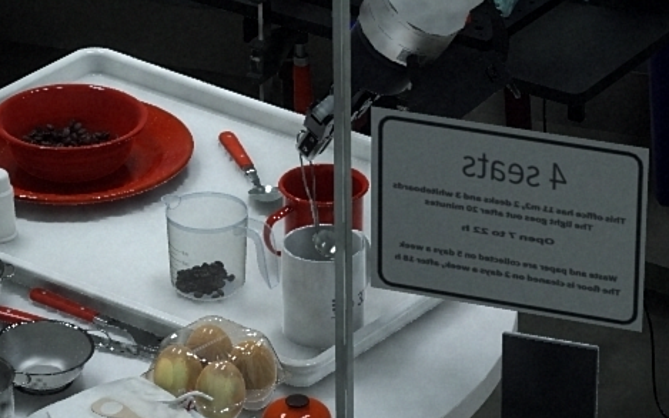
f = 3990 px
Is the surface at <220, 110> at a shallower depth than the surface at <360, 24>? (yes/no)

No

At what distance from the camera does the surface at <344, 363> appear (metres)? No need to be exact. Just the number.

2.9

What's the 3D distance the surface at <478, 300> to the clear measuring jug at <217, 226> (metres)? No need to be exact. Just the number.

1.2

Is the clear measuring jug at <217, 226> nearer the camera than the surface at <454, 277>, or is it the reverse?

surface at <454, 277>

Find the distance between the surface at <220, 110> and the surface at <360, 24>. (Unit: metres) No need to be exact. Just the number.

0.7

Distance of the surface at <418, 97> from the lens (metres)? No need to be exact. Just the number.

3.7

